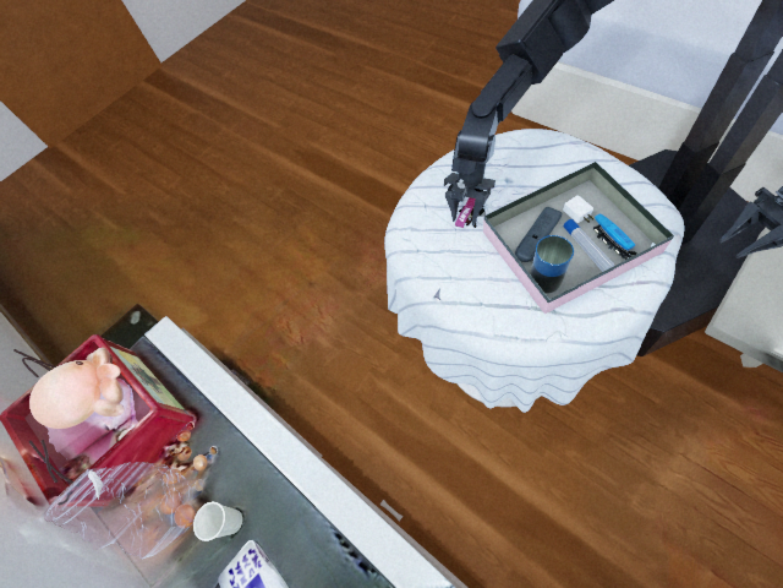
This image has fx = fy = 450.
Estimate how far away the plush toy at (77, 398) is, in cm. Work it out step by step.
True span ≈ 14.3 cm
Endpoints: (69, 362), (82, 421)
Span in the image = √((82 − 69)² + (421 − 362)²) = 60 px
Distance = focal length × true span / span in the image = 450 × 14.3 / 60 = 107.2 cm
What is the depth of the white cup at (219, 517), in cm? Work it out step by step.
True span ≈ 11.1 cm
Endpoints: (193, 525), (241, 512)
Span in the image = √((241 − 193)² + (525 − 512)²) = 50 px
Distance = focal length × true span / span in the image = 450 × 11.1 / 50 = 99.9 cm
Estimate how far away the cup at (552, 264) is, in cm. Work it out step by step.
True span ≈ 6.8 cm
Endpoints: (534, 257), (567, 270)
Span in the image = √((567 − 534)² + (270 − 257)²) = 35 px
Distance = focal length × true span / span in the image = 450 × 6.8 / 35 = 87.4 cm
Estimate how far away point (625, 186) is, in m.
1.030
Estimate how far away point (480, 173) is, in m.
0.952
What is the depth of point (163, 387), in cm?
127.8
